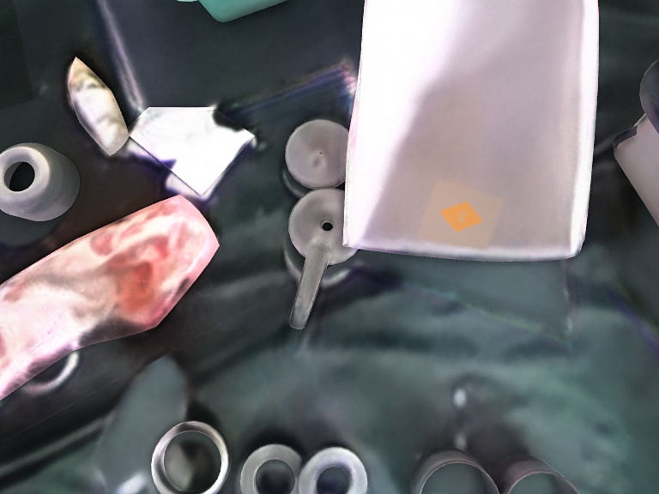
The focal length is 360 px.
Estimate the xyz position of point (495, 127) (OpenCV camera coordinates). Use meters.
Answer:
(0.153, -0.110, 0.333)

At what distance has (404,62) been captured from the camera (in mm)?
325

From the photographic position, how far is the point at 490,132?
0.334 meters

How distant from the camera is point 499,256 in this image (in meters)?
0.329

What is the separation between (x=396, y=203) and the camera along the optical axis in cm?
32.2

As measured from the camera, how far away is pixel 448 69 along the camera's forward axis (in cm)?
33.8

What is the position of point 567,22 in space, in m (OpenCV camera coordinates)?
(0.203, -0.191, 0.308)

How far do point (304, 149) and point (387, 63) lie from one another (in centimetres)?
10.5

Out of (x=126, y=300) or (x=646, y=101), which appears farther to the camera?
(x=126, y=300)

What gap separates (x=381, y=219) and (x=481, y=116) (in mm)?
136

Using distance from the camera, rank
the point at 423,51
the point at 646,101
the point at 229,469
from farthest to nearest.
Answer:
1. the point at 423,51
2. the point at 229,469
3. the point at 646,101

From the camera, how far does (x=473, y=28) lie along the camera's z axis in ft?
1.069

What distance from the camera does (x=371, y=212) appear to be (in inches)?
12.53

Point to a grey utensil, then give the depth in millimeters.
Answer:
(301, 217), 323 millimeters

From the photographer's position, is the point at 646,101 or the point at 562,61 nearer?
the point at 646,101

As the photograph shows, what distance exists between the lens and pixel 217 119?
0.350 meters

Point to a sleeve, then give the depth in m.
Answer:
(43, 205), 0.318 m

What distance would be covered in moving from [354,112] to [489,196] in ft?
0.478

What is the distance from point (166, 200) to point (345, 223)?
0.171 metres
